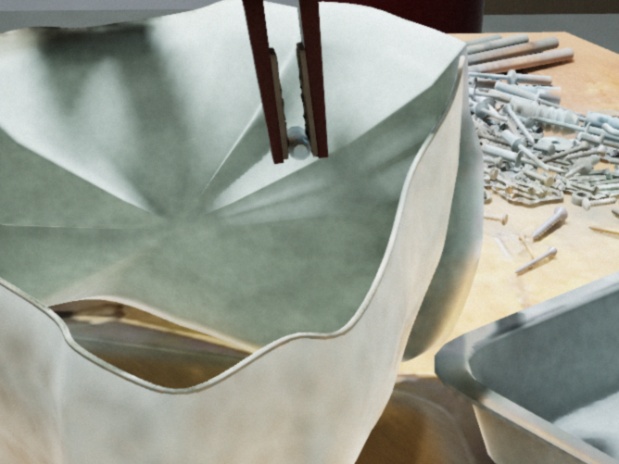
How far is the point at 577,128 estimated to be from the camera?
1.189 metres

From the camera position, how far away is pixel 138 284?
95.1 centimetres

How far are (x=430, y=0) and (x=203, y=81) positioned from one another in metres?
0.714

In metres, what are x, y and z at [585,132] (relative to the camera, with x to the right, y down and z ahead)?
(0.138, -0.050, 1.176)

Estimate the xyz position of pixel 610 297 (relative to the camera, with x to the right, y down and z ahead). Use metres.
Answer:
(0.121, 0.027, 0.945)

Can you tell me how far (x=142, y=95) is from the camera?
91.7cm

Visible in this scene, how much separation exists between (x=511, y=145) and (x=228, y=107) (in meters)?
0.283

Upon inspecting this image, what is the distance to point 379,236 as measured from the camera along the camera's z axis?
0.909 m

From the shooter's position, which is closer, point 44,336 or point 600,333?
point 44,336

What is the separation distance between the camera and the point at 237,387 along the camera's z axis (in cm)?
71.1

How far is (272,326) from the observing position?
3.078 ft

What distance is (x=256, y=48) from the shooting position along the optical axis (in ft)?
2.759

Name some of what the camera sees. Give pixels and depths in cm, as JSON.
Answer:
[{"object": "blind rivet", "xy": [512, 75], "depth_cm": 123.7}]

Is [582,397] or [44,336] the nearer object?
[44,336]

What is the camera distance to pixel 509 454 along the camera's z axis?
87.6 centimetres

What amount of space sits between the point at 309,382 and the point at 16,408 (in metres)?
0.098

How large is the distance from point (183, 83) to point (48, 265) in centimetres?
9.2
